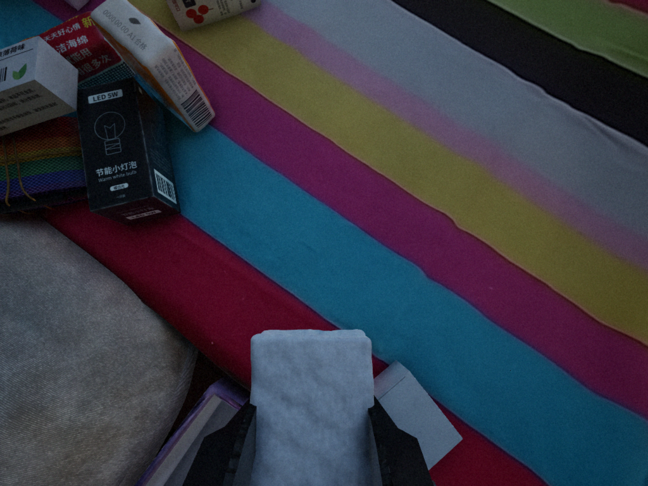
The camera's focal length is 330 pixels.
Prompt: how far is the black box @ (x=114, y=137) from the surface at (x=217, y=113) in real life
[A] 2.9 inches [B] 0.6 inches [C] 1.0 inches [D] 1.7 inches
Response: A

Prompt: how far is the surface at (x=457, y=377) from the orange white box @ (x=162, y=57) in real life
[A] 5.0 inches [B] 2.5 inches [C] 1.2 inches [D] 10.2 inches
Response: D

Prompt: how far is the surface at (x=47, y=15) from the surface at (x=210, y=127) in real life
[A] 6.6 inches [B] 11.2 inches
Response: A

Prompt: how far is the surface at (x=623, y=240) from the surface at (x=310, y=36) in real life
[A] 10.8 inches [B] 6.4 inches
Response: A

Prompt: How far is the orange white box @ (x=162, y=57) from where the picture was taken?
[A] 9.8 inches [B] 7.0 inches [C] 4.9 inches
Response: B

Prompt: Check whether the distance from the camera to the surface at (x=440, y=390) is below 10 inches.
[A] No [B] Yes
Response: B

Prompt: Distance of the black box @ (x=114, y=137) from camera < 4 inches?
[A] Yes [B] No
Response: B

